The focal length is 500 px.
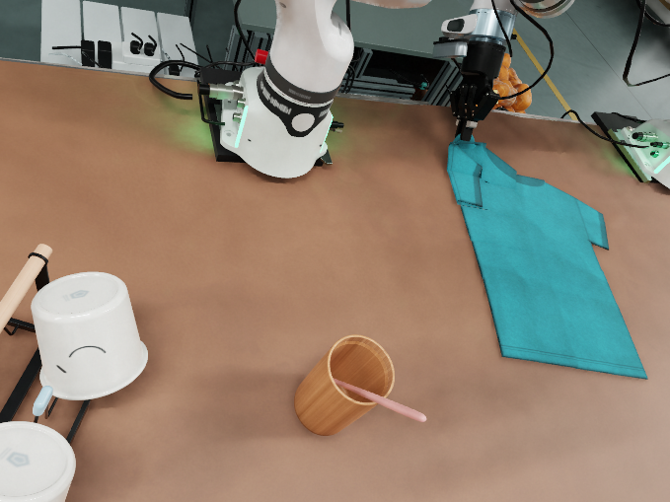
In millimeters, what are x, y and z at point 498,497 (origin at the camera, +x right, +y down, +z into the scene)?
(214, 323, 662)

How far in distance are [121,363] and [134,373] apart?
22 millimetres

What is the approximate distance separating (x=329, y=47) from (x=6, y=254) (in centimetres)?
47.7

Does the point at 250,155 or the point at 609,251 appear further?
the point at 609,251

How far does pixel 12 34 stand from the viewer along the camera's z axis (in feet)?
5.968

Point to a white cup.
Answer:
(112, 356)

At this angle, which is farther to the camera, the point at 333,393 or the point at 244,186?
the point at 244,186

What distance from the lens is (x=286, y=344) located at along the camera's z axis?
67.4cm

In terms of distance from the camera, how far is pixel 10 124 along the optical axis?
2.323ft

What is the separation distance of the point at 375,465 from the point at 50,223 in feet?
1.707

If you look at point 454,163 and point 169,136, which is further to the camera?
point 454,163

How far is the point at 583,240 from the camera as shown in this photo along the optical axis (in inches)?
41.04

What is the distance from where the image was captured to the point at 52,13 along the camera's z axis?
158.1 cm

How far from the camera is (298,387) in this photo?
0.637 m

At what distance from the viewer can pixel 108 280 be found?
48.1cm

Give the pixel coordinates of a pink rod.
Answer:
(357, 391)

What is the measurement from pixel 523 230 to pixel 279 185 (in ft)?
1.607

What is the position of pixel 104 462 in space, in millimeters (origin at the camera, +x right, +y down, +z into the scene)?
(-243, 222, 521)

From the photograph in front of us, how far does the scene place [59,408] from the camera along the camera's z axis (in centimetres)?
53.3
